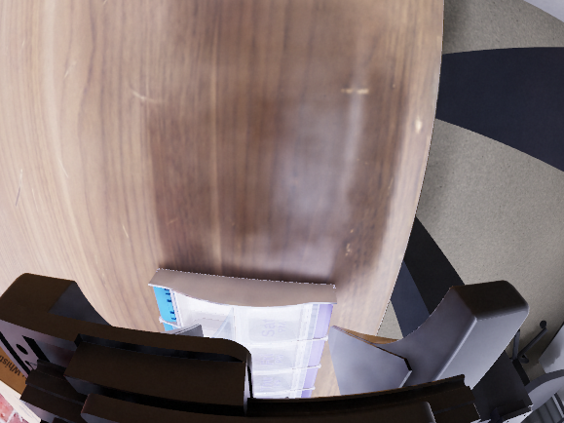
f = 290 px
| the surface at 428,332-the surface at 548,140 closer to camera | the surface at 428,332 |
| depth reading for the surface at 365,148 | 0.14 m |
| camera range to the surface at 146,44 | 0.12 m |
